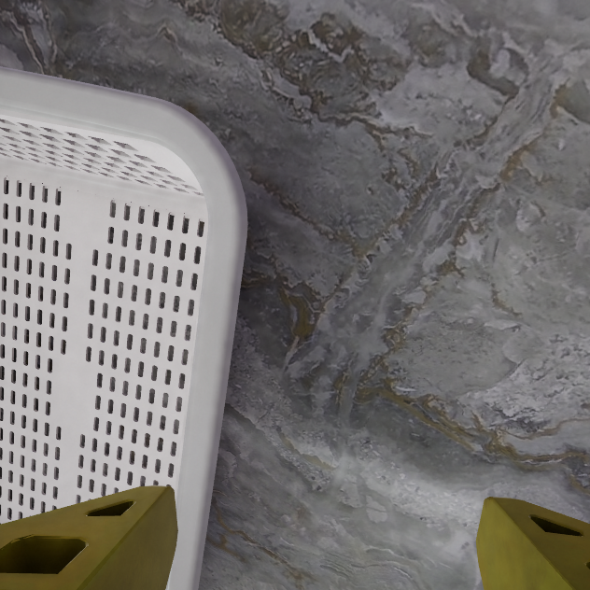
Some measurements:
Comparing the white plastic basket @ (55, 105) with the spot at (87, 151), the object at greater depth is the spot at (87, 151).
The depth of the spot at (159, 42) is 256 millimeters.
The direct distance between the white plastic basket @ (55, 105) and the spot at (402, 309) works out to 176 millimeters.
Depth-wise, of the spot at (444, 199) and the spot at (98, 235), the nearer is the spot at (444, 199).
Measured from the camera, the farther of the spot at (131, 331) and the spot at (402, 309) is the spot at (131, 331).
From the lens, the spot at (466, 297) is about 243 millimeters away.
